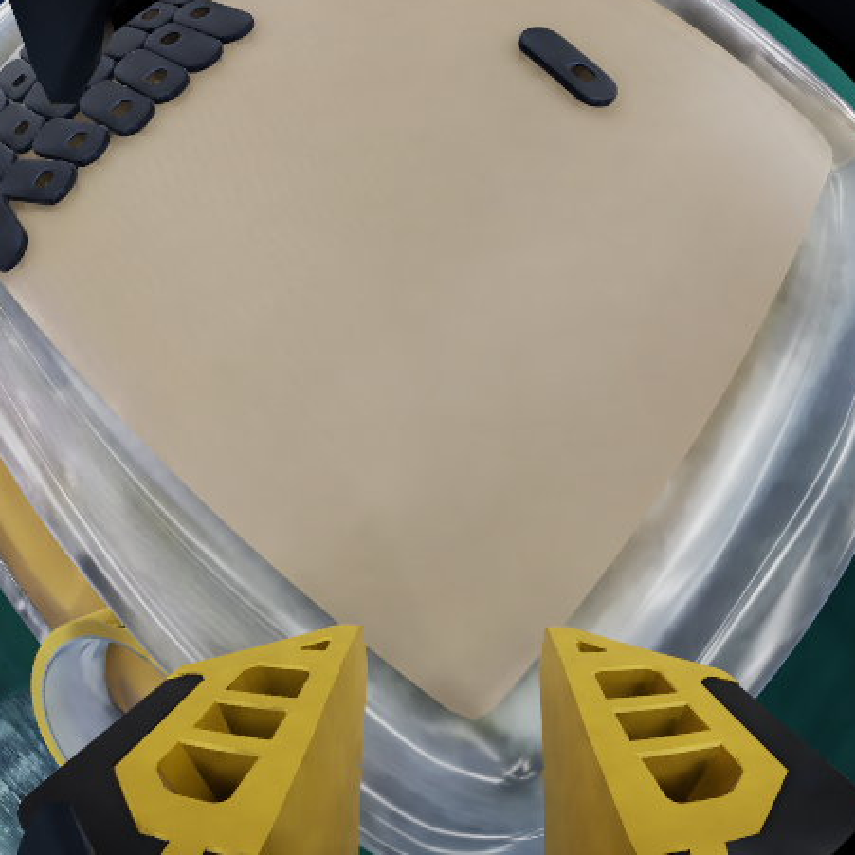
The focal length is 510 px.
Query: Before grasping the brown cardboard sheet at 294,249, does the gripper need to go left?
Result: yes
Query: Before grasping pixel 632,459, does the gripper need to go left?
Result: no
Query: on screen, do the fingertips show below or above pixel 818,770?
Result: In the camera image, the fingertips are above pixel 818,770.
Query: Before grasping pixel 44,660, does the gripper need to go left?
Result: yes
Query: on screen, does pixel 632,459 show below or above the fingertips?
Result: In the photo, pixel 632,459 is above the fingertips.
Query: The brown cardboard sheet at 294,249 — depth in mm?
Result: The brown cardboard sheet at 294,249 sits about 152mm away.
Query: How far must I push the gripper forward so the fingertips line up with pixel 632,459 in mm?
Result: Something like 70mm.
